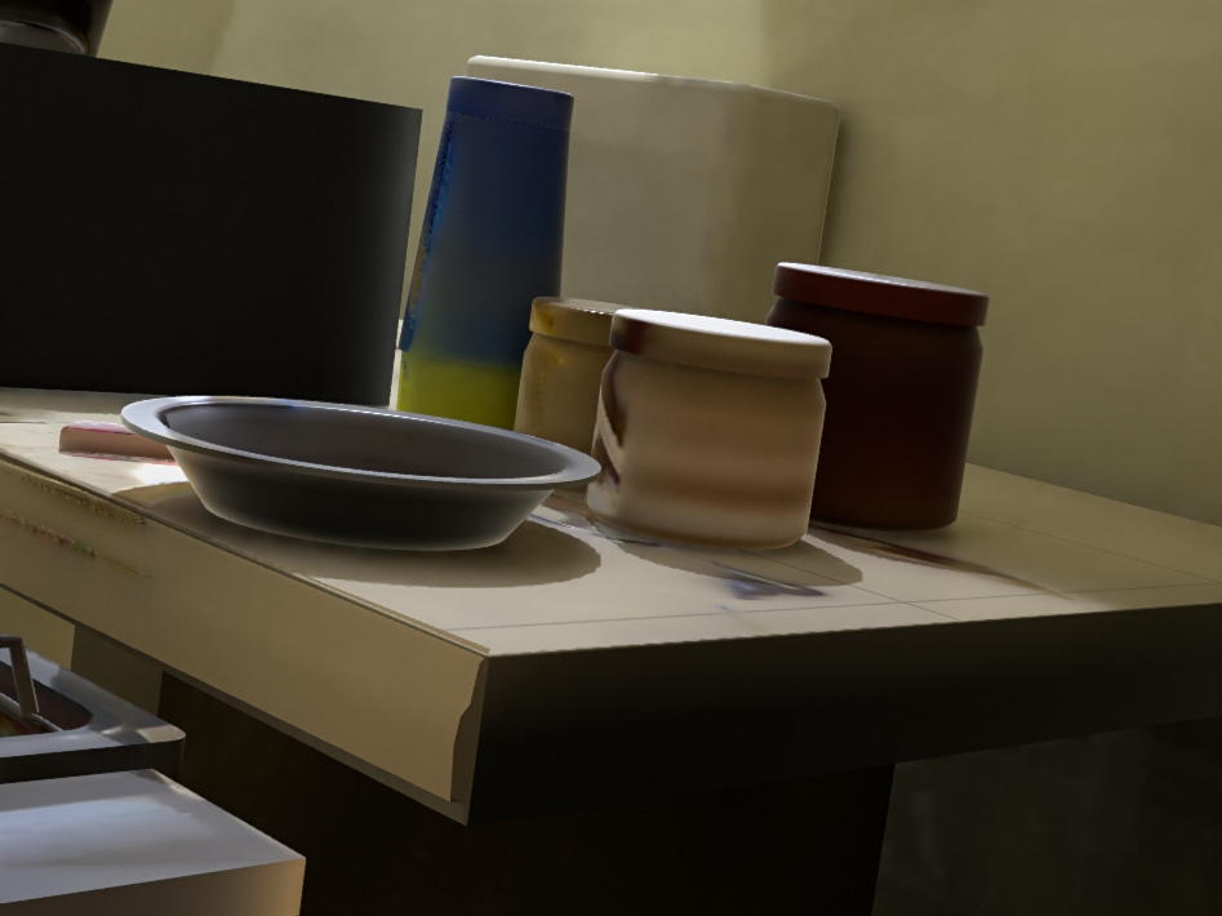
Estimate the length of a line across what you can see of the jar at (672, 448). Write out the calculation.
Real size ≈ 10.7 cm
Edges: (593, 437), (815, 470)
Size in the image = sqrt((815 - 593)^2 + (470 - 437)^2) = 224 px
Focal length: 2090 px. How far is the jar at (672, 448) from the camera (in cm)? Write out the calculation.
Distance from the camera = focal length * real size / size in the image = 2090 * 10.7 / 224 = 99.8 cm
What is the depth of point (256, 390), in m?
1.244
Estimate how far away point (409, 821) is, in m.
1.208
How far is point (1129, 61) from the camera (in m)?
1.394
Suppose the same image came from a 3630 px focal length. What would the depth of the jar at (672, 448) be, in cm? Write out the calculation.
Distance from the camera = focal length * real size / size in the image = 3630 * 10.7 / 224 = 173.4 cm
